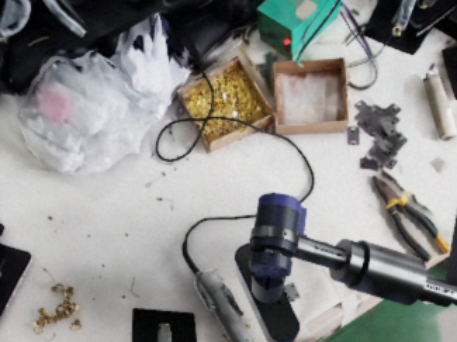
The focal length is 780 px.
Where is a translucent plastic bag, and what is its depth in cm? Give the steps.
Pixel: (101, 110)
Endpoints: (25, 141), (179, 60)
Size in pixels = √((179 − 25)² + (141 − 60)²) = 174 px
Actual size ≈ 34.3 cm
Depth = focal length × actual size / size in pixels = 780 × 34.3 / 174 = 153.8 cm
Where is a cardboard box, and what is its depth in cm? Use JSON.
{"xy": [304, 130], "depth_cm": 150.1}
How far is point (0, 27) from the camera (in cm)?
146.7
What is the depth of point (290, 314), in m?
1.160
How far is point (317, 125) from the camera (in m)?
1.488
